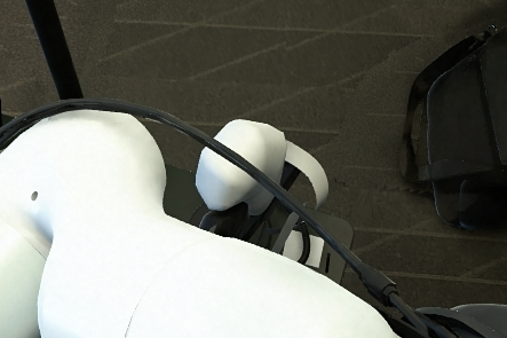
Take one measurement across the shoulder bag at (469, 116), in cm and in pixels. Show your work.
Real size: about 46.8 cm
Endpoints: (469, 36), (469, 229)
Apparent size = 229 - 36 = 193 px
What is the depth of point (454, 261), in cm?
184.3
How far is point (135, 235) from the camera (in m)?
0.429
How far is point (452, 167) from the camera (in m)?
1.774
